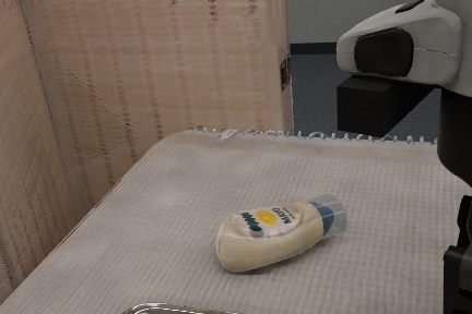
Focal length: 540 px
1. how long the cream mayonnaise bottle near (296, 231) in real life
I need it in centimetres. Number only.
12.1
